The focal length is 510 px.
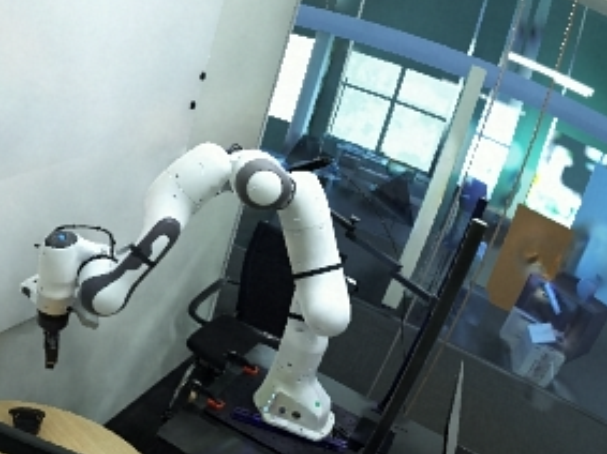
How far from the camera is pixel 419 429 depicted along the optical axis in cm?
145.7

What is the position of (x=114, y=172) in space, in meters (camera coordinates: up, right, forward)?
(0.172, -0.544, 1.421)

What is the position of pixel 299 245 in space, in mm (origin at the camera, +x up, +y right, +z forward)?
(-39, -9, 1091)

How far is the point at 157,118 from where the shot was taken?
153.5cm

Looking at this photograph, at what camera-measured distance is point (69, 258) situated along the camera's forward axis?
94.8 centimetres

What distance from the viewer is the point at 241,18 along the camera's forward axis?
1865mm

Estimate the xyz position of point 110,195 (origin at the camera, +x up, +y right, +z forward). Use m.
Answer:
(0.103, -0.567, 1.442)

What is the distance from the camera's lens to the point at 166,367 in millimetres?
2469

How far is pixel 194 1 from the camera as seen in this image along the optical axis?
1.470 metres

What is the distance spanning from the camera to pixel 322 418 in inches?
47.65

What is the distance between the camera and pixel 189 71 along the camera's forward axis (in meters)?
1.608

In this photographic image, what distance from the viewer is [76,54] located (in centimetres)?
109.4
